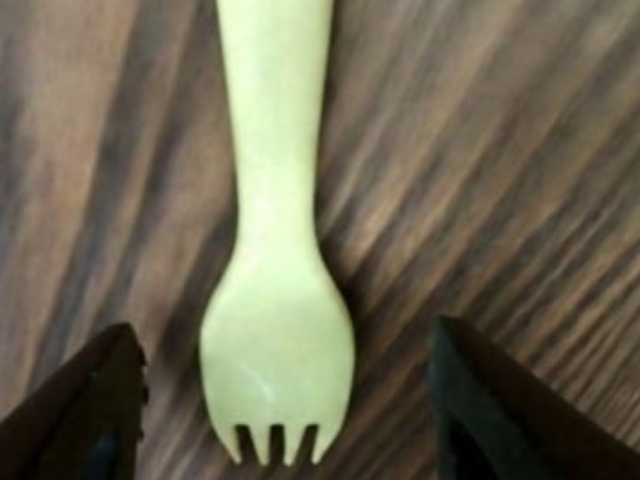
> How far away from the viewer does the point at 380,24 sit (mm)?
81 millimetres.
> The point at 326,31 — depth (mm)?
76 millimetres.
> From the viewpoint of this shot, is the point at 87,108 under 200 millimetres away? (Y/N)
Y.
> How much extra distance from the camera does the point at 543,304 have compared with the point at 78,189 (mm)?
21 millimetres.
